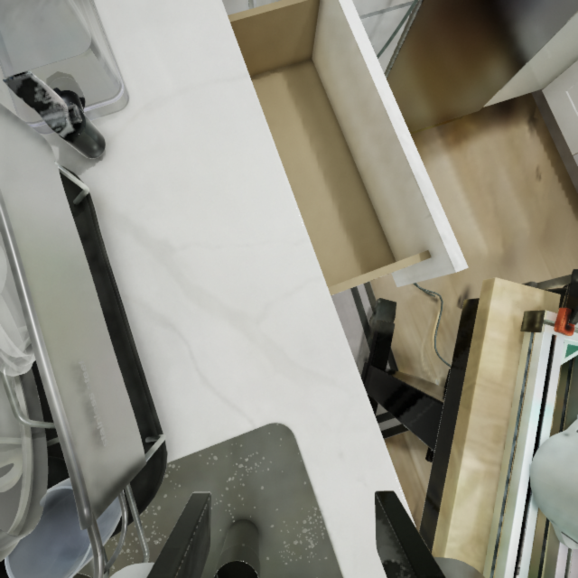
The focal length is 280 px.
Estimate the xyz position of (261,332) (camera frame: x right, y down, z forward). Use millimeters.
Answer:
(-28, 45, 288)

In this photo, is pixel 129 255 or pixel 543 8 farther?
pixel 543 8

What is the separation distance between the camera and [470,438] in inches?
18.65

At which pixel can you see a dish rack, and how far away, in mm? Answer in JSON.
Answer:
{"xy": [89, 424], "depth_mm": 166}

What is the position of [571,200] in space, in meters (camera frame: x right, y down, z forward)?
(1.345, -0.420, 1.329)

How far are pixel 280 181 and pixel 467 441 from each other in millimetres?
516

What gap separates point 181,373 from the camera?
280mm

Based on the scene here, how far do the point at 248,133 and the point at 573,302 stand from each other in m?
0.558

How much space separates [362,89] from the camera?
0.423 metres

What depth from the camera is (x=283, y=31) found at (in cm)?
47.3

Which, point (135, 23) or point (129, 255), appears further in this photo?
point (135, 23)

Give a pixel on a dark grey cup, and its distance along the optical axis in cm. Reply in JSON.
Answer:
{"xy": [228, 564], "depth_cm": 45.3}

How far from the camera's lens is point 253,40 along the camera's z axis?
469 millimetres

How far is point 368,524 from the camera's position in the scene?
0.273m

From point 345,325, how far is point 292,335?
95.2 centimetres

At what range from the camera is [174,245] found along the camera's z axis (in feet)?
0.960

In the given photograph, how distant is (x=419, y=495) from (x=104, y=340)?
1.424 metres

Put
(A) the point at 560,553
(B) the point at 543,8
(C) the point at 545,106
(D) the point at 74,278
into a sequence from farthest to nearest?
1. (C) the point at 545,106
2. (B) the point at 543,8
3. (A) the point at 560,553
4. (D) the point at 74,278

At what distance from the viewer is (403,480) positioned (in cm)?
115.9
